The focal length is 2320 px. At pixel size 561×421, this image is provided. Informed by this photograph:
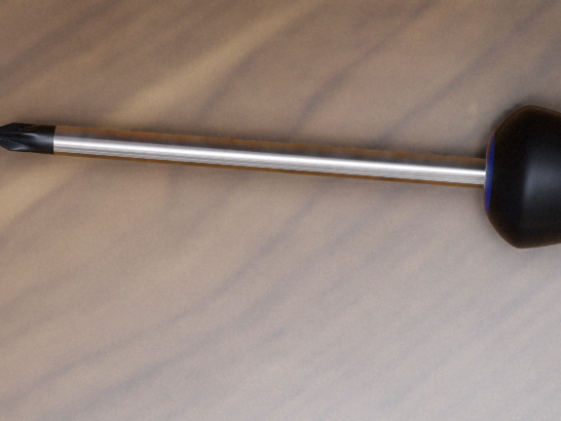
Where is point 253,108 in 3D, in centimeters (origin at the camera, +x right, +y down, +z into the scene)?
(-0.6, -2.1, 47.9)

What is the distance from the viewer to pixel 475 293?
1.559 feet

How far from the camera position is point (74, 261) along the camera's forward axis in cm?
47.5

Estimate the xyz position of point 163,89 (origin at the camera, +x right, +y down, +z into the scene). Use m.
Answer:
(-0.024, -0.025, 0.479)

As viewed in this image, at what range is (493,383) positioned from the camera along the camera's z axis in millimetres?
473

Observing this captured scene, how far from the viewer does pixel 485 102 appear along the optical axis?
1.573 feet

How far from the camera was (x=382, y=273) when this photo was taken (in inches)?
18.72

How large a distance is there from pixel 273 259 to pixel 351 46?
47 millimetres

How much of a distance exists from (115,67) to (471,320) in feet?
0.295

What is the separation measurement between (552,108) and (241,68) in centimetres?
6.5

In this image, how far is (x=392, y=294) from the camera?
0.475 meters

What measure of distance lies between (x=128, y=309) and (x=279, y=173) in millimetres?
42

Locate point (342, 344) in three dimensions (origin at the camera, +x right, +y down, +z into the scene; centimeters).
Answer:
(1.3, 2.7, 47.4)

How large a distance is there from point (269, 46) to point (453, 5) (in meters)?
0.039

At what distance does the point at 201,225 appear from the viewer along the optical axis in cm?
47.6

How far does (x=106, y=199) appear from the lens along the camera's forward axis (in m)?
0.476

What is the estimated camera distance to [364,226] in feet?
1.563
